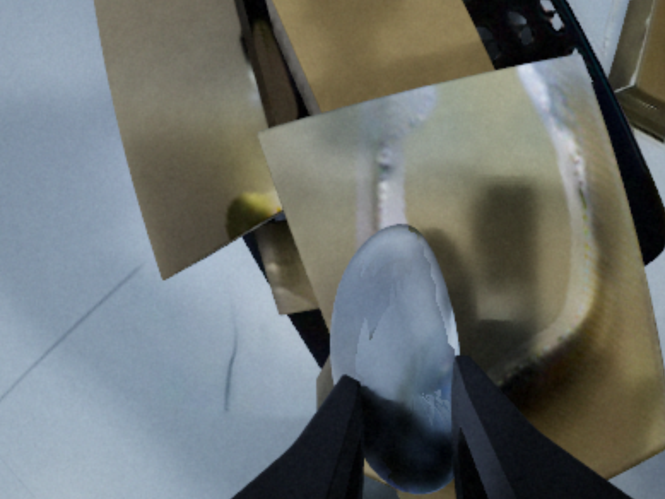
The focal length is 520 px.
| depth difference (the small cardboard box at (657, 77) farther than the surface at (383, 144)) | 34.7 cm |
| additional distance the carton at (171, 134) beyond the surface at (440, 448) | 14.2 cm |
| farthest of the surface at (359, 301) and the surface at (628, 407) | the surface at (628, 407) |
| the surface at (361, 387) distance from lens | 9.5 cm |
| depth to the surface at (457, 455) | 9.1 cm |
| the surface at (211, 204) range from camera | 24.4 cm |
